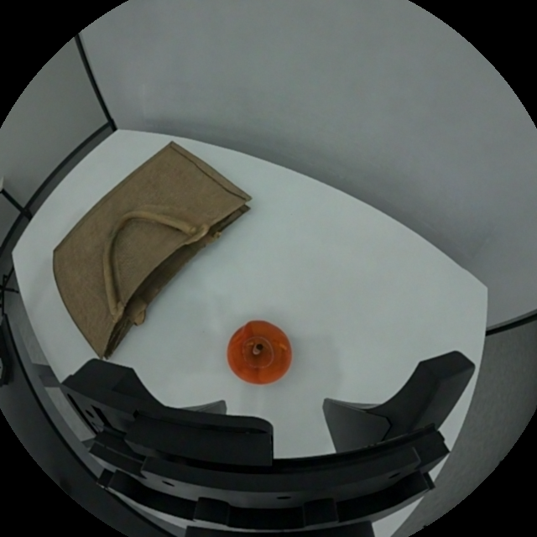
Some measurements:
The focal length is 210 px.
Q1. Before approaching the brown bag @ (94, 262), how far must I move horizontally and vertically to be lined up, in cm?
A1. Relative to where the gripper currently aims, the brown bag @ (94, 262) lies 31.8 cm to the left and 7.7 cm up.

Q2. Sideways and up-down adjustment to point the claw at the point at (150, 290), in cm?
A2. For the TCP to aim directly at the point at (150, 290), the required in-plane correction is 19.7 cm to the left and 2.7 cm up.

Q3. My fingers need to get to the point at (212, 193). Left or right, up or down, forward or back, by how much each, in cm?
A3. Expressed in the hand's own frame, the displacement to the point at (212, 193) is 10.3 cm to the left, 18.0 cm up and 25.1 cm forward.

